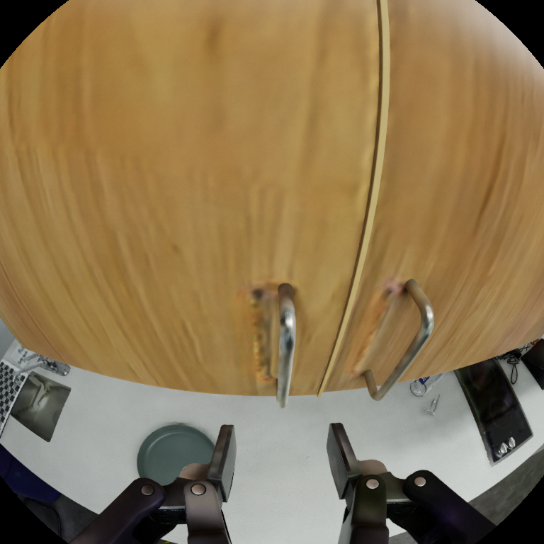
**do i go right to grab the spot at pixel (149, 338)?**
No.

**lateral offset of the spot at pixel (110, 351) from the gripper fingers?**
Left by 15.6 centimetres.

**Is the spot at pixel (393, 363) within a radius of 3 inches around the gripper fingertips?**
No.

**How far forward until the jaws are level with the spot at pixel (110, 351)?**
7.1 centimetres.

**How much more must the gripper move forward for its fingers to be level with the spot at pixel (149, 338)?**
5.8 centimetres.

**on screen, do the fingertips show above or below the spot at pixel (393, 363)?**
Below.

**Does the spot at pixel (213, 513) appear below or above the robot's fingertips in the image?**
Below.

